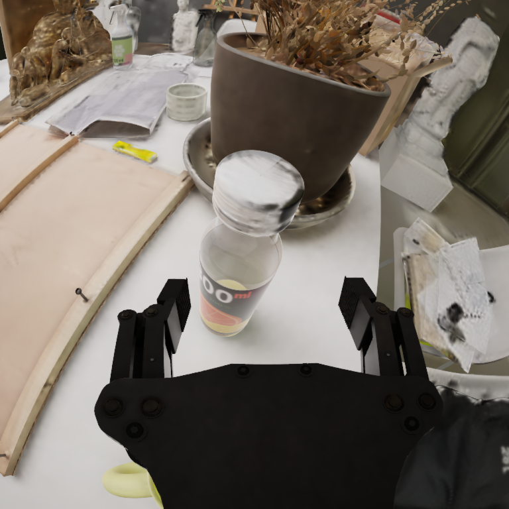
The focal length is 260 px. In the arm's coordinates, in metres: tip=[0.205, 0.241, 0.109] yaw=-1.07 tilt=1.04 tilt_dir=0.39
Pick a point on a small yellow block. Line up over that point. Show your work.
Small yellow block: at (144, 156)
Where the gripper would land: (230, 352)
Offset right in the picture: about -0.156 m
Offset up in the picture: about 0.281 m
Picture right, in the arm's axes = (cos(yaw), sin(yaw)) = (cos(-1.07), sin(-1.07)) = (0.480, -0.877)
Picture up, in the arm's axes = (-sin(yaw), cos(yaw)) = (0.877, 0.480)
Move = offset right * picture right + offset up * picture up = -0.156 * (0.480, -0.877) + 0.281 * (0.877, 0.480) = (0.172, 0.272) m
Target = tip + move = (0.205, 0.241) + (0.172, 0.272) = (0.377, 0.513) m
Distance to move = sqrt(0.172^2 + 0.272^2) = 0.322 m
Already lined up (within 0.02 m)? 0.322 >= 0.02, so no
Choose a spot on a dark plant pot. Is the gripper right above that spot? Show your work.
Dark plant pot: at (327, 128)
Where the gripper would land: (230, 352)
Offset right in the picture: about 0.072 m
Offset up in the picture: about 0.181 m
Picture right, in the arm's axes = (cos(yaw), sin(yaw)) = (cos(-1.07), sin(-1.07)) = (0.480, -0.877)
Picture up, in the arm's axes = (-sin(yaw), cos(yaw)) = (0.877, 0.480)
Move = offset right * picture right + offset up * picture up = 0.072 * (0.480, -0.877) + 0.181 * (0.877, 0.480) = (0.193, 0.024) m
Target = tip + move = (0.205, 0.241) + (0.193, 0.024) = (0.398, 0.265) m
Distance to move = sqrt(0.193^2 + 0.024^2) = 0.194 m
Lined up (within 0.02 m)? 0.194 >= 0.02, so no
